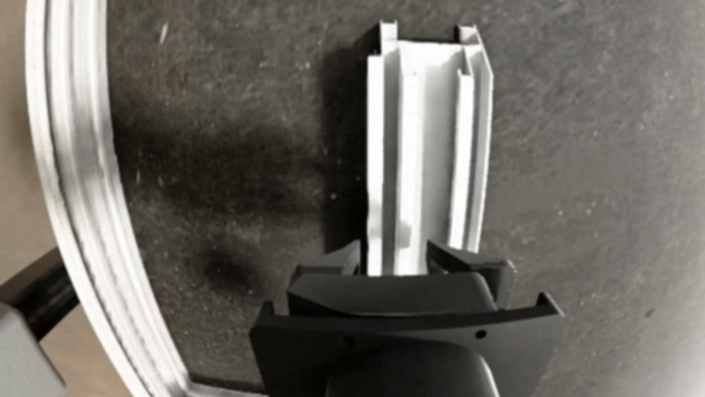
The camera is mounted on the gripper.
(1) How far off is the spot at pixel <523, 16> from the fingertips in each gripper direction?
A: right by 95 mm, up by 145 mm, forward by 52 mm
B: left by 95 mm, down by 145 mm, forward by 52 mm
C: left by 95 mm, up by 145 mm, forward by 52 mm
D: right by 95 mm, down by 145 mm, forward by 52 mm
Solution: A
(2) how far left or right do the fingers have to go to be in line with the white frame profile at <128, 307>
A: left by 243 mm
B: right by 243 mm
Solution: A
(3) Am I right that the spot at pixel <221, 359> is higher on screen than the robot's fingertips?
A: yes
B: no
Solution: B
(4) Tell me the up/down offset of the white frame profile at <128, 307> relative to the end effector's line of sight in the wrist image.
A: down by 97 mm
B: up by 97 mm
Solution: A
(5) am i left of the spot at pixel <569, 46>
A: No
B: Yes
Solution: B
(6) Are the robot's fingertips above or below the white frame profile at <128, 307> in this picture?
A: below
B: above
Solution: B
